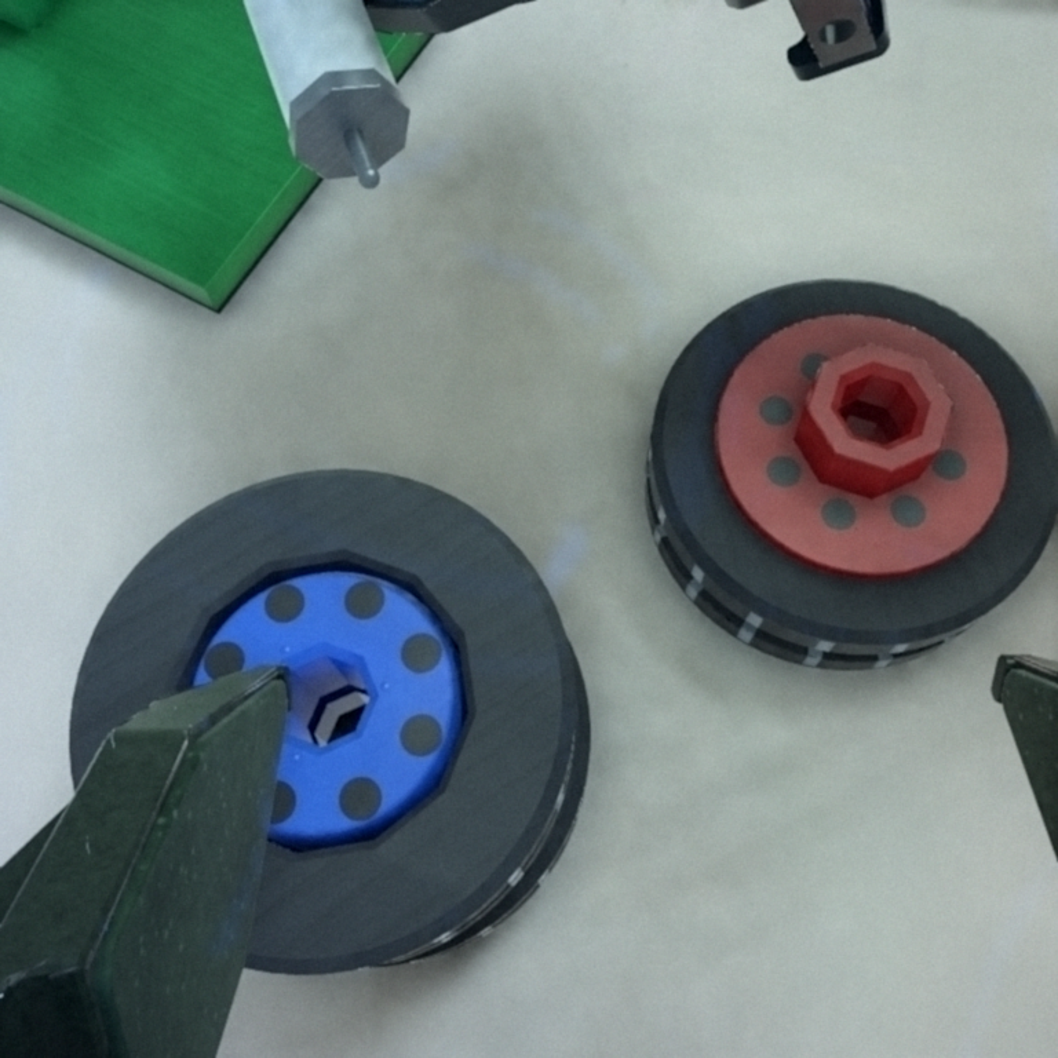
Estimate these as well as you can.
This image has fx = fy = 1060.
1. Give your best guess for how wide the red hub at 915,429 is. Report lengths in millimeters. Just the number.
50
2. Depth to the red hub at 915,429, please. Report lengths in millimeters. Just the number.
173
